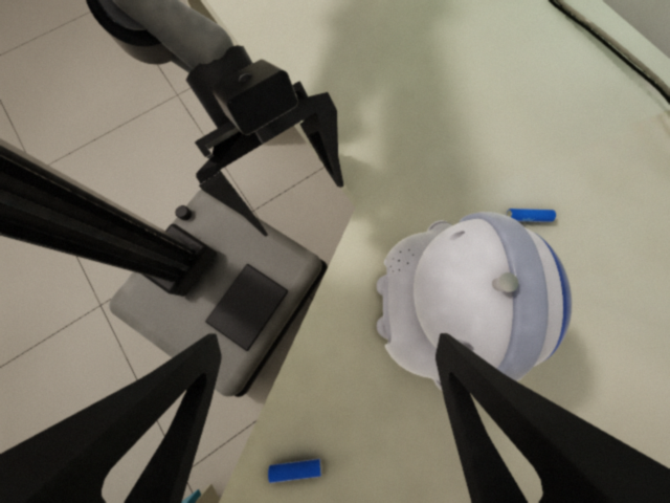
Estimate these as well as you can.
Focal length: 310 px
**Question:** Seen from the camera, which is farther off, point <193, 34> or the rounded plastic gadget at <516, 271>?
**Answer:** Point <193, 34>

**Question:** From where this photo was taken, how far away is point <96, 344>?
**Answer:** 41.0 inches

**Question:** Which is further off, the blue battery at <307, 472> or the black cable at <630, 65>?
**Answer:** The black cable

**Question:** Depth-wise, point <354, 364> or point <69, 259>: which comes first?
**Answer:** Point <354, 364>

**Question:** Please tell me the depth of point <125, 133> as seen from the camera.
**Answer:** 48.6 inches

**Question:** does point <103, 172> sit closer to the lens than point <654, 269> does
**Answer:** No

